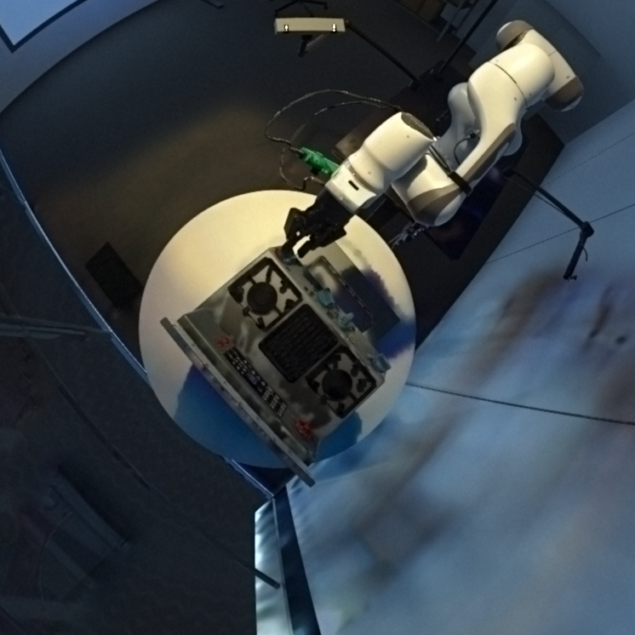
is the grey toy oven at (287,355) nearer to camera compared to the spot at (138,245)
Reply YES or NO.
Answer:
YES
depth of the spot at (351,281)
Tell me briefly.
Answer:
The camera is 1.015 m from the spot at (351,281).
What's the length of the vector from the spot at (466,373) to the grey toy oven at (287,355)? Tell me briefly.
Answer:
Straight line: 1.120 m.
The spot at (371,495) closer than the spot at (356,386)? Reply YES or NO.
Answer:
NO
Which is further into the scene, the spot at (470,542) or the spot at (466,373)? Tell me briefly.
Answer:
The spot at (466,373) is the farther one.
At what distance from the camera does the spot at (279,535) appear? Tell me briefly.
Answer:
Estimated at 1.506 m.
